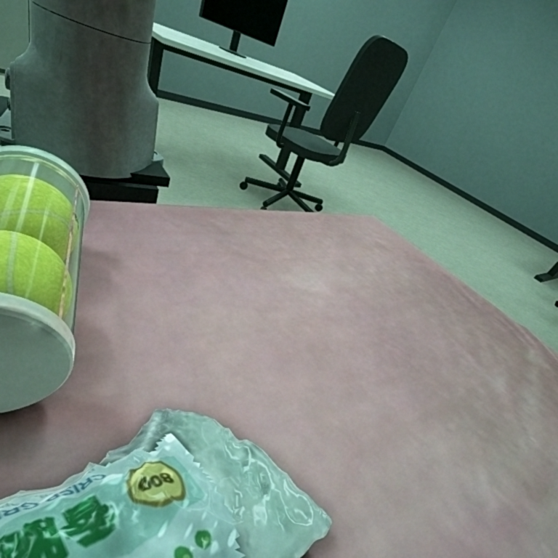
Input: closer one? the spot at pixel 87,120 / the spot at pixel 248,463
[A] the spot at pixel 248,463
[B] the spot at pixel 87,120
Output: [A]
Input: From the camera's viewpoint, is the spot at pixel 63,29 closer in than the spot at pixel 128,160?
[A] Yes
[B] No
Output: [A]
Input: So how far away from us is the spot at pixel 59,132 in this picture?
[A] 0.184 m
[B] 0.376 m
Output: [B]
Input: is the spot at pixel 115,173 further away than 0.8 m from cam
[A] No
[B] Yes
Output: [A]
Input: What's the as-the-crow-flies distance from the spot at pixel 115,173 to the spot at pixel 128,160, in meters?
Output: 0.023 m.
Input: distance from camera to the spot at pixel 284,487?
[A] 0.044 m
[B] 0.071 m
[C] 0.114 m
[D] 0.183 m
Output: [D]
